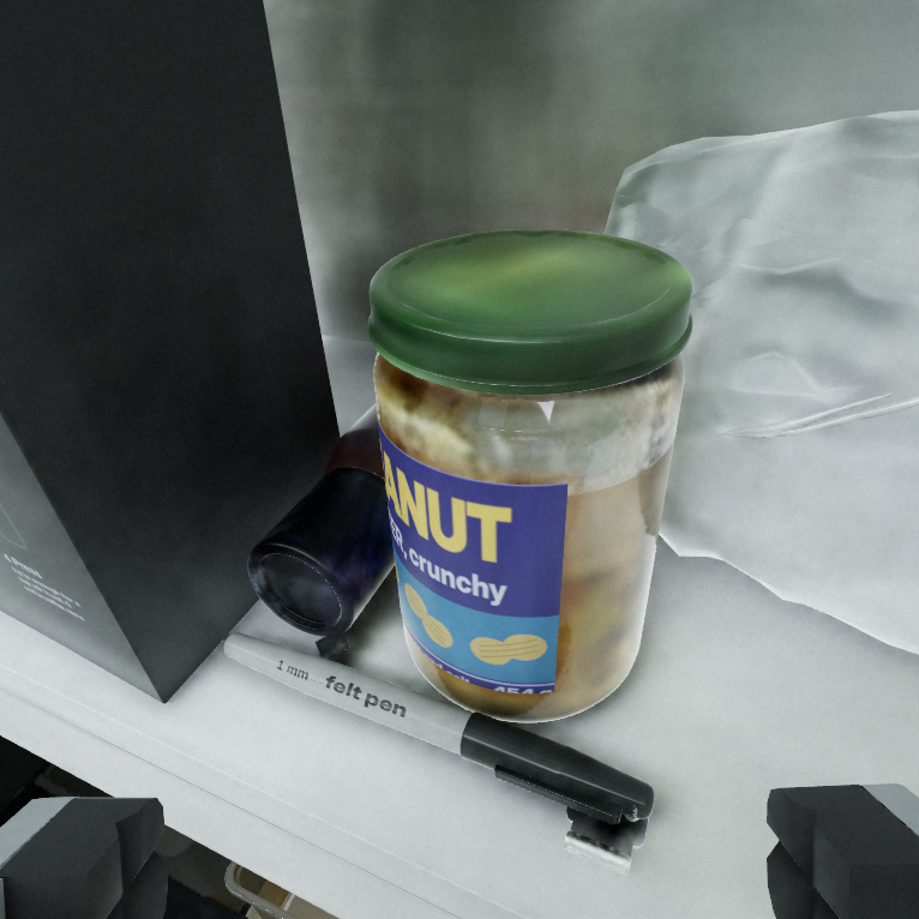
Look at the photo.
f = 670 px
gripper to the cylindrical container seen at (336, 546) move?? left right up down fwd back
(in metres) Format: JSON Count right and down and forward as positive.

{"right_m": -0.038, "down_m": -0.014, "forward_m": 0.124}

Could you tell me the side and height adjustment to line the gripper up with point (422, 857) (metres)? Format: JSON Use signs: + is right and down.

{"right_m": -0.009, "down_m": 0.059}

How far forward must the end effector still travel before its fingertips draw level with the marker seen at (367, 689) (metres)? Format: JSON

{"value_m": 0.114}

fingertips to point (160, 158), forward component along the gripper's pointing direction only (metres)? Format: JSON

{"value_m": 0.089}

Right or left: which way to slide the gripper toward the marker seen at (367, 689)? Format: JSON

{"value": "left"}

